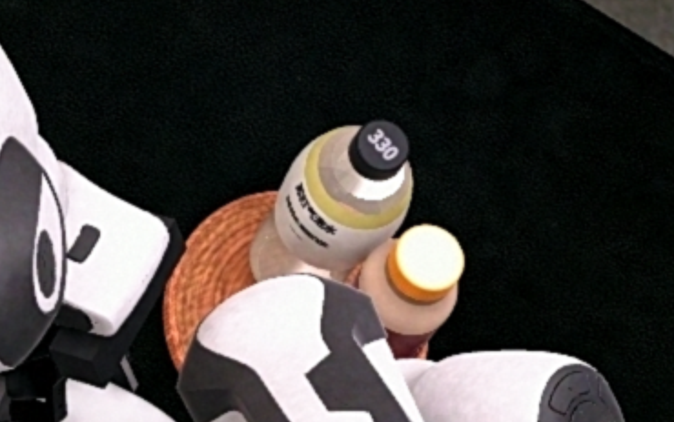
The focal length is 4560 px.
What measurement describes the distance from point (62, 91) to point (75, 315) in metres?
0.422

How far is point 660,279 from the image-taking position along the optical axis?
269.6 cm

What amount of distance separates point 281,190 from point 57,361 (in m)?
0.309

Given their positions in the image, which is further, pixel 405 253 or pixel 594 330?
pixel 594 330

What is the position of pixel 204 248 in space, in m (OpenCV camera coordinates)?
(-0.076, 0.021, 2.612)

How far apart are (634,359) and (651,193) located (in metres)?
0.108

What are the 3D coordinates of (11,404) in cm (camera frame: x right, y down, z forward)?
(-16.8, 10.0, 235.7)

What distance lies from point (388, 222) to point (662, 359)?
10.12 inches

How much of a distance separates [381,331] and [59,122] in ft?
1.796

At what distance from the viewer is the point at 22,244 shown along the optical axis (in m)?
2.124

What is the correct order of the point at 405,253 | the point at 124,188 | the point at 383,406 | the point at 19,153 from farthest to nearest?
the point at 124,188 → the point at 405,253 → the point at 19,153 → the point at 383,406

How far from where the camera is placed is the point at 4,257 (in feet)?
6.944

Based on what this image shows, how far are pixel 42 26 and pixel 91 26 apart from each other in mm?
29

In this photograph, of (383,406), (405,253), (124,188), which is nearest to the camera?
(383,406)

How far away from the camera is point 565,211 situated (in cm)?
269.6

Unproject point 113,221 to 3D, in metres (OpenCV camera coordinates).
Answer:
(-0.110, 0.005, 2.247)

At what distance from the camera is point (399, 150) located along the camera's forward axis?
8.074ft

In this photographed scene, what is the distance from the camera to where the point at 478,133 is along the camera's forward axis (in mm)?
2699

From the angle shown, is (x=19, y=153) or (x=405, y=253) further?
(x=405, y=253)

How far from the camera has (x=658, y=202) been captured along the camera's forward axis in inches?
106.90

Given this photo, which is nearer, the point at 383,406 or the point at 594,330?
the point at 383,406

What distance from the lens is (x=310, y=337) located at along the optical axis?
207.6cm

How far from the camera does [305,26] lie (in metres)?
2.695
